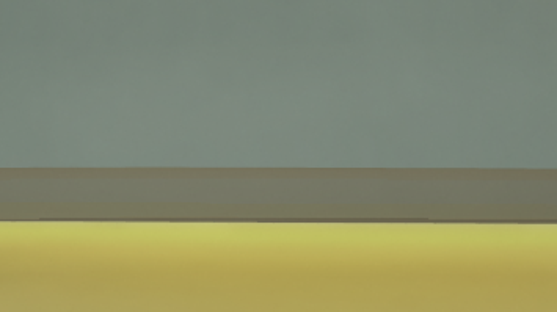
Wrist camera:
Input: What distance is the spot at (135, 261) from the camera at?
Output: ~95mm
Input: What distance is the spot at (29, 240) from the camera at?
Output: ~95mm
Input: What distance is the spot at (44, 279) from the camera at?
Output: ~94mm
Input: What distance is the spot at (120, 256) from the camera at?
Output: ~95mm
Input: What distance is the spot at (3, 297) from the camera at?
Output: ~94mm
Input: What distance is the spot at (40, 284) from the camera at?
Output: ~94mm
